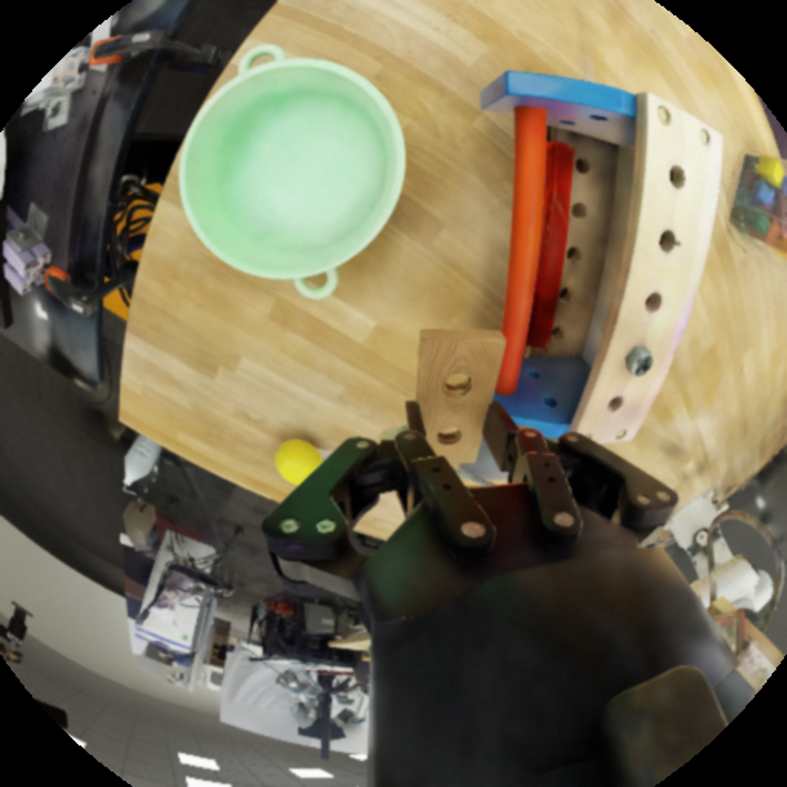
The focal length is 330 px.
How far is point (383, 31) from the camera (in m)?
0.132
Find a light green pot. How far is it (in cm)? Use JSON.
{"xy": [308, 134], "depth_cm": 18.5}
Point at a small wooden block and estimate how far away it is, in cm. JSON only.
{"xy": [432, 361], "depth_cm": 14.8}
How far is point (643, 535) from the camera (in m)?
0.076
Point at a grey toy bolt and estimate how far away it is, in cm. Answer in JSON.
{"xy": [643, 360], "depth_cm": 16.4}
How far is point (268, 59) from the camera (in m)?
0.140
